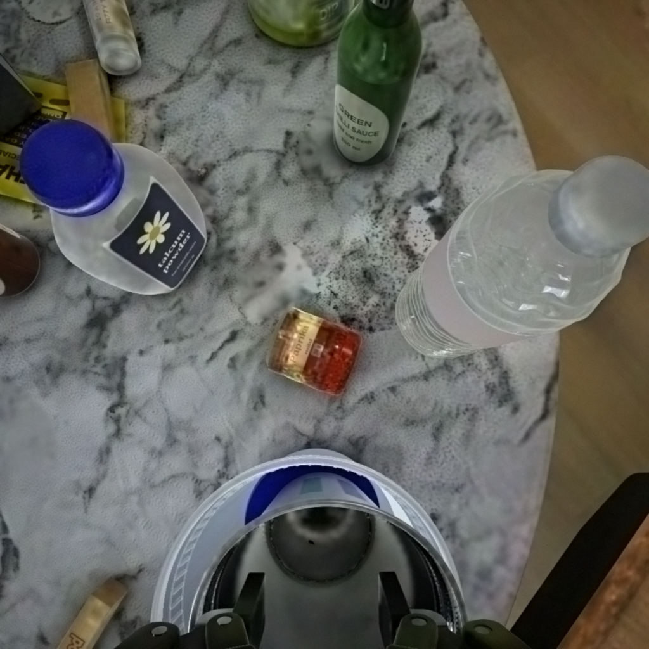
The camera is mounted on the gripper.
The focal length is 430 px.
Along the tool's pointing axis, how far past the tip is the small jar @ (315, 341), in inches? Reply in plain English.

The small jar @ (315, 341): 2.7 inches.

What lateral correction lines the TCP up with the small jar @ (315, 341), in inches? Reply in plain English.

0.2 inches to the left to line up with the small jar @ (315, 341).

Gripper needs to face the green bottle @ (383, 80). What's the shift across and up/down, in inches? Reply in plain English.

That's 1.3 inches to the right and 10.0 inches up.

